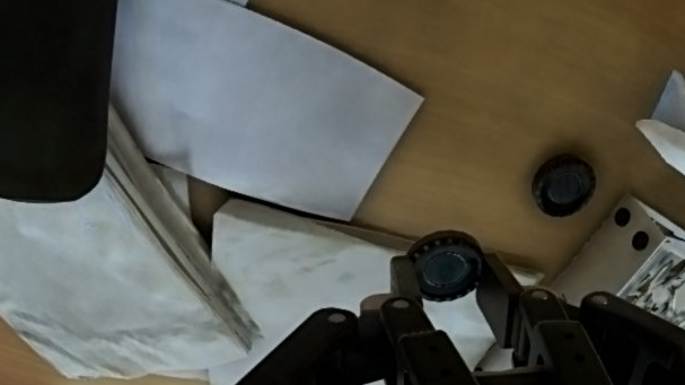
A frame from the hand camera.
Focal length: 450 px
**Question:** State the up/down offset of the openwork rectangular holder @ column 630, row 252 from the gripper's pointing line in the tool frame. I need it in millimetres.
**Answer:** 4 millimeters up

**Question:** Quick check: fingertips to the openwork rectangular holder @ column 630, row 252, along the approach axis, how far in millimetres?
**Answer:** 13 millimeters

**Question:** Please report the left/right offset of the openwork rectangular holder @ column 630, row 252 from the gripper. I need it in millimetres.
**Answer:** 95 millimeters to the right

